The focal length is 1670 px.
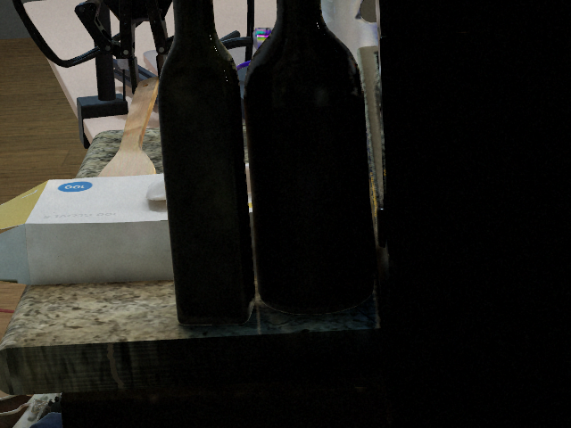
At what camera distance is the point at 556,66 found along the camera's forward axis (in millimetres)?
1154

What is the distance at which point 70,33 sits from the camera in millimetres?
2817

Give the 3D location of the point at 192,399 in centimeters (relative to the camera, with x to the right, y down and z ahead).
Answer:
(-6.8, 13.4, 121.1)

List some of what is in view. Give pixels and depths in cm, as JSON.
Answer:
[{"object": "olive oil bottle", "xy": [307, 257], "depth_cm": 122.3}, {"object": "dark bottle", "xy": [227, 275], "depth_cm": 121.7}]

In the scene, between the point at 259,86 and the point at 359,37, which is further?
the point at 359,37

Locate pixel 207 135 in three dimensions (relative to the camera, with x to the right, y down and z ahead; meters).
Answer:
(-0.055, -0.055, 1.185)

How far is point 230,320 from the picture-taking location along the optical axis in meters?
1.228

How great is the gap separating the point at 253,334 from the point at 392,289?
10.8 centimetres

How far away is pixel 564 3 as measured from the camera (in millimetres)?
1146

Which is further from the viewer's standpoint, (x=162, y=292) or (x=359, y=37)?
(x=359, y=37)

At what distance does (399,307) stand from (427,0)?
23.8 centimetres

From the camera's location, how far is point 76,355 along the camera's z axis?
1219 mm

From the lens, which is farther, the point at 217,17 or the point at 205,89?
the point at 217,17

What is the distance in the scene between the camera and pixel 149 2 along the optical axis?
1.695m

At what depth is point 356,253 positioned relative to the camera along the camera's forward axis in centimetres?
123.6

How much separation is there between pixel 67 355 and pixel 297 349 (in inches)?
6.61

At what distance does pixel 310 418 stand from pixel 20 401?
2.797ft

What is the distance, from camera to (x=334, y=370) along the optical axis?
4.004ft
